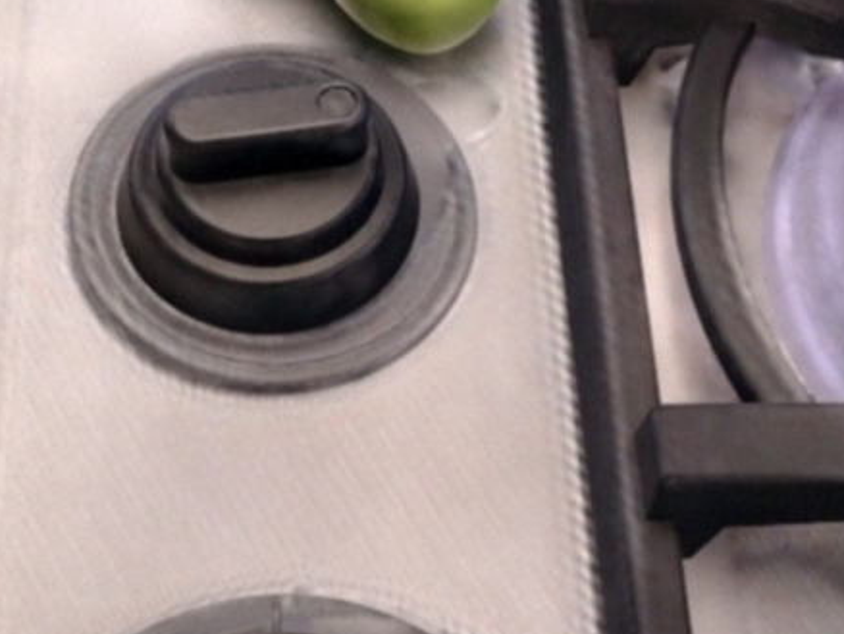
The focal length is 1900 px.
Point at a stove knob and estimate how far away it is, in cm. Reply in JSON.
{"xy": [328, 184], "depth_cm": 21.9}
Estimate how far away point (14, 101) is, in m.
0.238
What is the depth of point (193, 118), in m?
0.213
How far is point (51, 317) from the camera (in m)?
0.222
